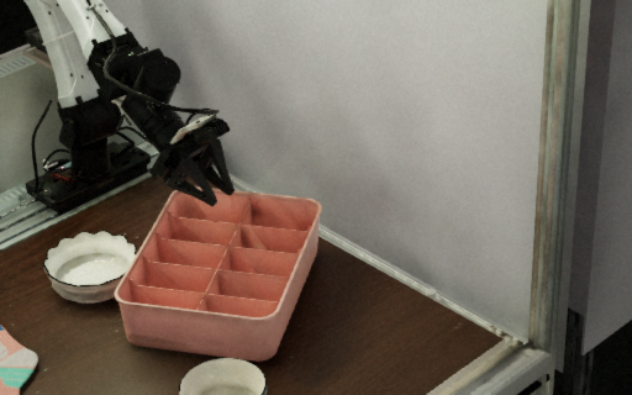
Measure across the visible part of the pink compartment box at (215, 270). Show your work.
Actual size ~ 24.9 cm
Edges: (133, 260), (304, 282)
Size in pixels = sqrt((304 - 133)**2 + (282 - 260)**2) = 172 px
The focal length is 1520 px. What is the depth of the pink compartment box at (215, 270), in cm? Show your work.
Distance = focal length * actual size / size in pixels = 1520 * 24.9 / 172 = 220.0 cm
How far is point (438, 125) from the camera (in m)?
2.160
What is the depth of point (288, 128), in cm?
242.5
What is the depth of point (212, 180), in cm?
223.6
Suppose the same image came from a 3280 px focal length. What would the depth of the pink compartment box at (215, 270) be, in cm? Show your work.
Distance = focal length * actual size / size in pixels = 3280 * 24.9 / 172 = 474.8 cm
